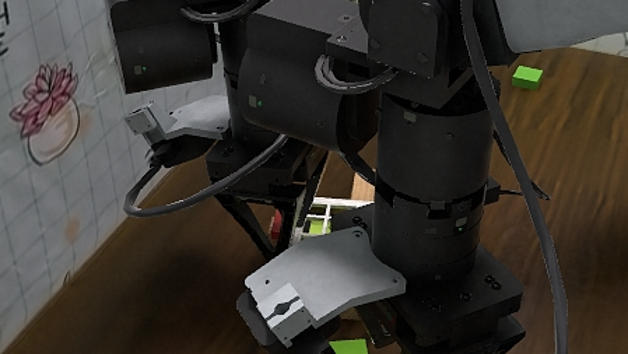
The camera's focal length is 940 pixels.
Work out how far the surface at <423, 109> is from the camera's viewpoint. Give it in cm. About 43cm.
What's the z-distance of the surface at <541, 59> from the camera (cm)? About 108cm.
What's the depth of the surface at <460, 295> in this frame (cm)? About 48cm.
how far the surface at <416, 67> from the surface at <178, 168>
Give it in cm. About 54cm.
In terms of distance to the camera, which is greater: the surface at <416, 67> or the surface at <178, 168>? The surface at <178, 168>.
